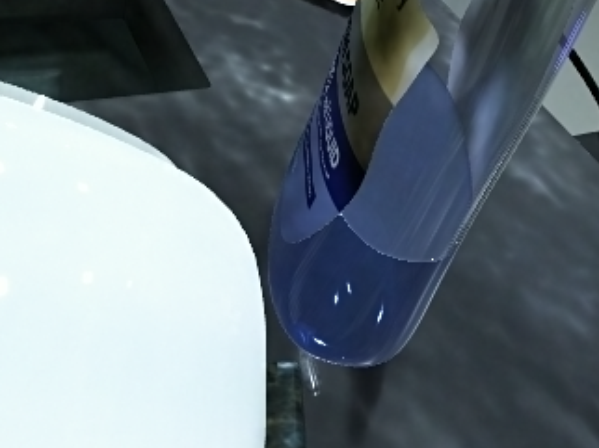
Prompt: Can you tell how far the surface at 268,62 is from the camera? (Unit: mm) Leave out the unit.
Response: 347

Prompt: Estimate how far from the lens the dish soap bottle at 406,108 is. (Unit: mm) Leave out the unit.
Response: 157

Prompt: Give me the direct distance from the surface at 598,184 to the dish soap bottle at 406,108. (Unit: mm) Leave out the unit.
Response: 222

Prompt: What is the Euclidean distance between the surface at 495,264 and the surface at 354,383? (Unit: mm) Leave out the unit.
Response: 91

Prompt: What is the distance between the camera and the surface at 598,184? (Unit: mm) Leave out the unit.
Response: 342

Prompt: between the surface at 101,396 and the surface at 354,383 which is further from camera
Response: surface at 354,383

